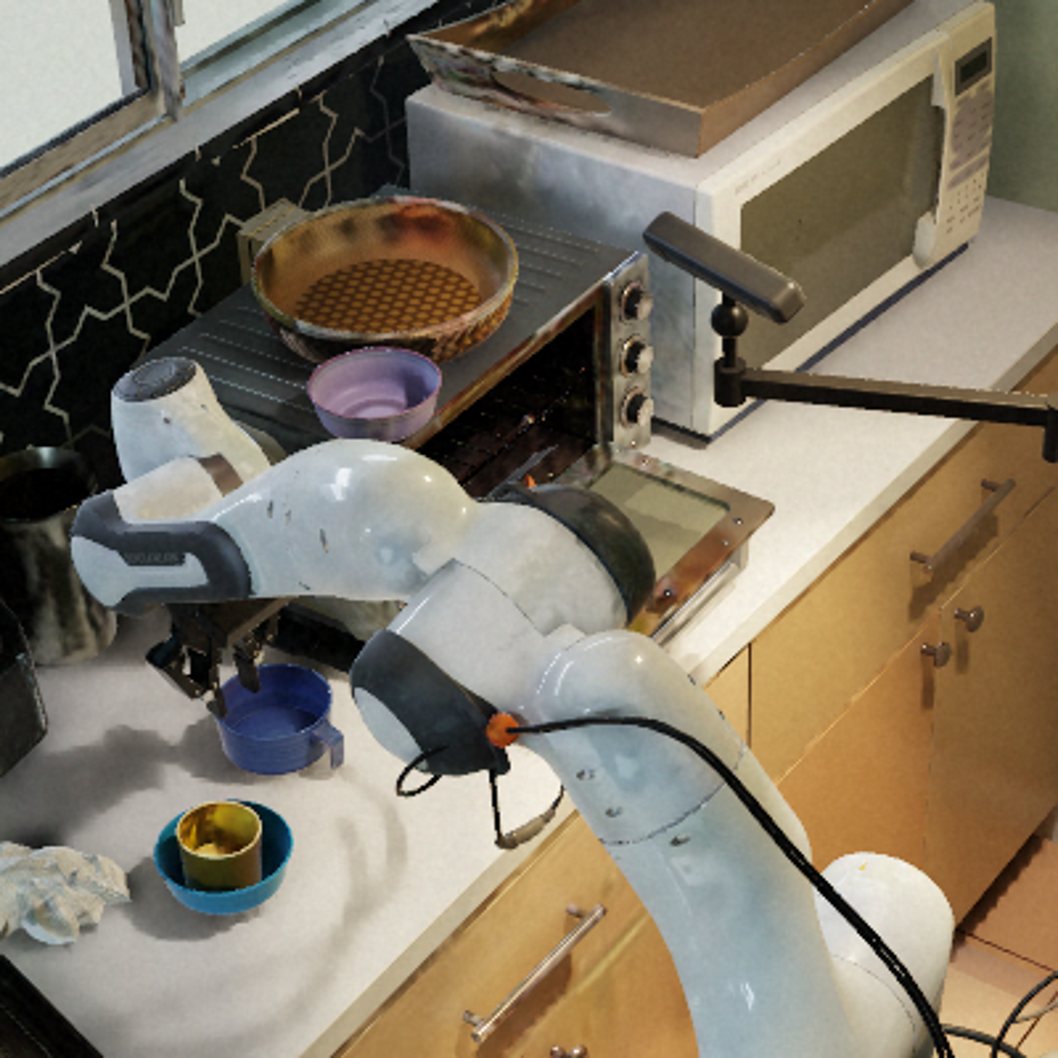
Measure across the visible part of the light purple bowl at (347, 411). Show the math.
True size ≈ 11.6 cm
Edges: (306, 394), (438, 394)
Size in pixels = 438 - 306 = 132 px
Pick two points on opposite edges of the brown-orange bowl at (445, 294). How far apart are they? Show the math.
True size ≈ 24.7 cm
Edges: (251, 280), (515, 280)
Size in pixels = 515 - 251 = 264 px
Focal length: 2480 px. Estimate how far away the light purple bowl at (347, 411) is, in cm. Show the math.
Distance = focal length · true size / size in pixels = 2480 · 11.6 / 132 = 217.9 cm
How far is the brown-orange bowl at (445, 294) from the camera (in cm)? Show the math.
Distance = focal length · true size / size in pixels = 2480 · 24.7 / 264 = 232.0 cm
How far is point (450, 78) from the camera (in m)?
2.582
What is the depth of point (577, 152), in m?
2.482
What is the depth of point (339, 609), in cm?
230.3
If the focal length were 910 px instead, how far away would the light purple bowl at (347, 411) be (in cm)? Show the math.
Distance = focal length · true size / size in pixels = 910 · 11.6 / 132 = 80.0 cm
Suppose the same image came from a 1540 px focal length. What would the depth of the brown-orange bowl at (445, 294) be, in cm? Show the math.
Distance = focal length · true size / size in pixels = 1540 · 24.7 / 264 = 144.1 cm
